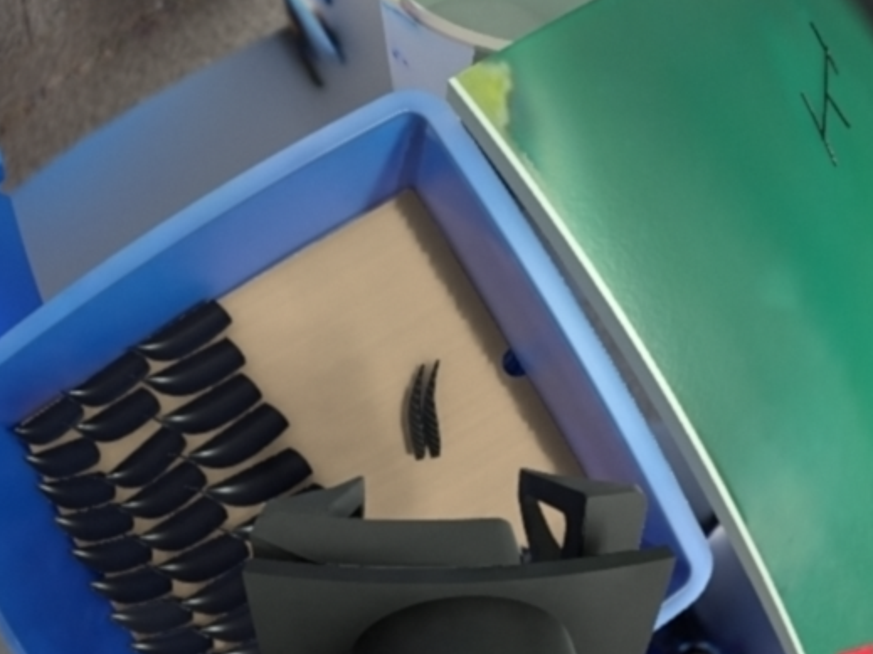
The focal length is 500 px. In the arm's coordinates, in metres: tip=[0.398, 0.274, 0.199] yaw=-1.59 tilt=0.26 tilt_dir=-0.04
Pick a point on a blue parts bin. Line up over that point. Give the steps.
Blue parts bin: at (315, 172)
Spot straight below the gripper: (427, 428)
Error right in the image ≈ -0.077 m
Error up in the image ≈ 0.179 m
Image right, in the arm's axes = (cos(yaw), sin(yaw)) = (cos(-1.59), sin(-1.59)) = (-0.019, -1.000)
Image up, in the arm's axes = (-sin(yaw), cos(yaw)) = (1.000, -0.019)
Move = error right × image right + error up × image up = -0.077 × (-0.019, -1.000) + 0.179 × (1.000, -0.019) = (0.180, 0.074) m
Target = tip + move = (0.398, 0.274) + (0.180, 0.074) = (0.578, 0.348) m
Distance to move = √(0.180² + 0.074²) = 0.195 m
Lined up already (within 0.02 m)? 0.195 ≥ 0.02, so no
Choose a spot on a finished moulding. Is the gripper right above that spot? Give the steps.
Finished moulding: at (63, 456)
Spot straight below the gripper: (427, 428)
Error right in the image ≈ -0.372 m
Error up in the image ≈ -0.064 m
Image right, in the arm's axes = (cos(yaw), sin(yaw)) = (cos(-1.59), sin(-1.59)) = (-0.019, -1.000)
Image up, in the arm's axes = (-sin(yaw), cos(yaw)) = (1.000, -0.019)
Move = error right × image right + error up × image up = -0.372 × (-0.019, -1.000) + (-0.064) × (1.000, -0.019) = (-0.057, 0.373) m
Target = tip + move = (0.398, 0.274) + (-0.057, 0.373) = (0.341, 0.647) m
Distance to move = √((-0.057)² + 0.373²) = 0.377 m
Lined up (within 0.02 m)? 0.377 ≥ 0.02, so no
